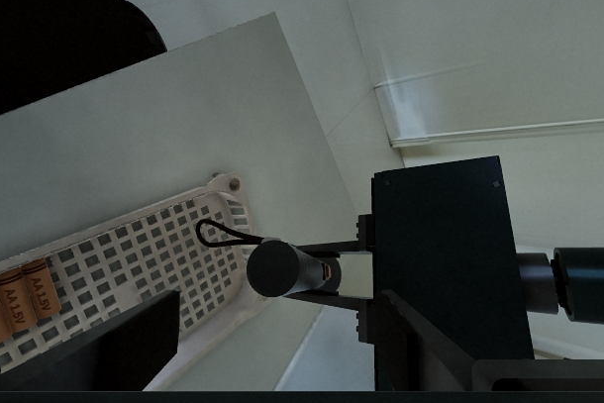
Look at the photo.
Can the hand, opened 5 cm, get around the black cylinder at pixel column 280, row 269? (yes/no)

Yes.

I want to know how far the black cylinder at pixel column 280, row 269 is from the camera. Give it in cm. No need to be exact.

Approx. 15 cm.

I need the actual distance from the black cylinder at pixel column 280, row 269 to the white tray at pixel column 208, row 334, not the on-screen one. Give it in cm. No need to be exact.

Approx. 24 cm.

